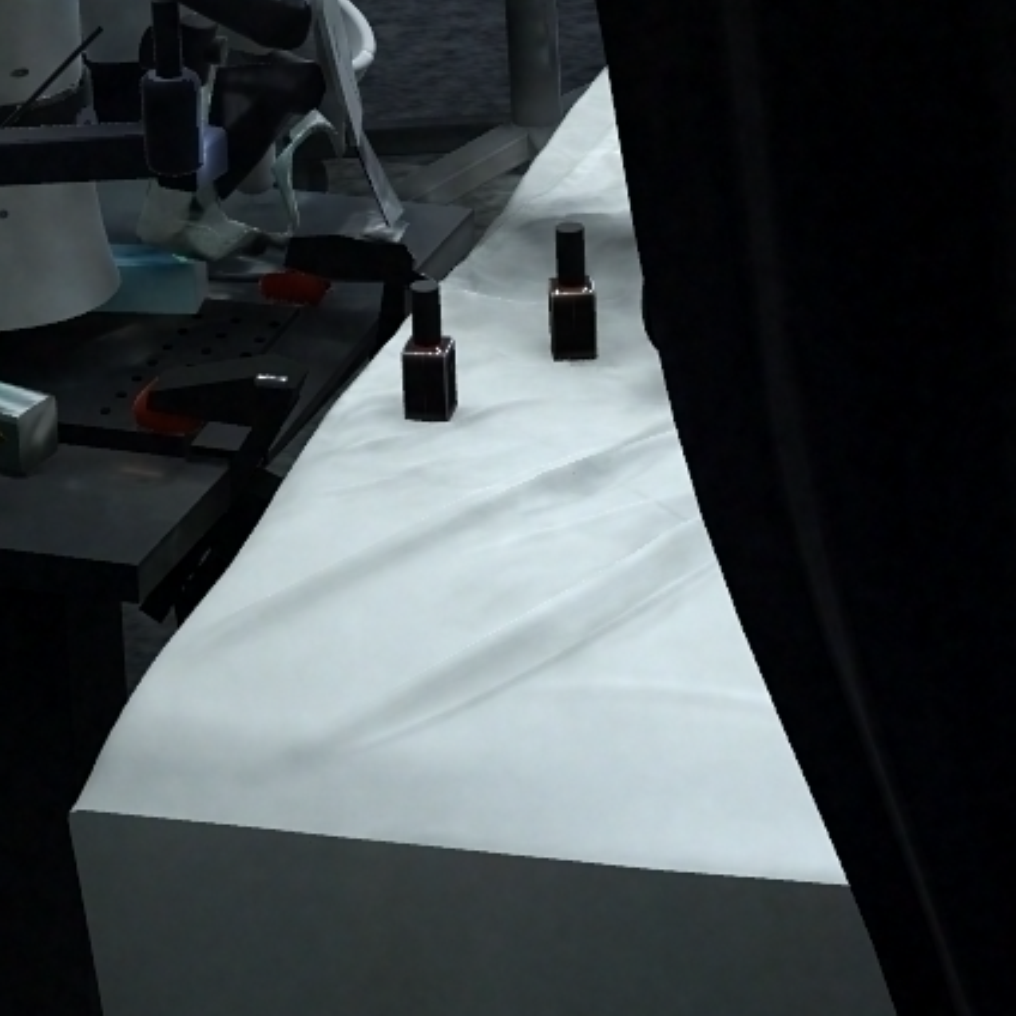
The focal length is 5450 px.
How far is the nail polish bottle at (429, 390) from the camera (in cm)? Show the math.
True span ≈ 4.5 cm
Edges: (427, 347), (431, 421)
Apparent span = √((431 − 427)² + (421 − 347)²) = 74 px
Depth = focal length × true span / apparent span = 5450 × 4.5 / 74 = 331.4 cm
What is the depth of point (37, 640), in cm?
342.6
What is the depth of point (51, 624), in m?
3.418
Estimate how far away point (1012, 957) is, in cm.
231.2
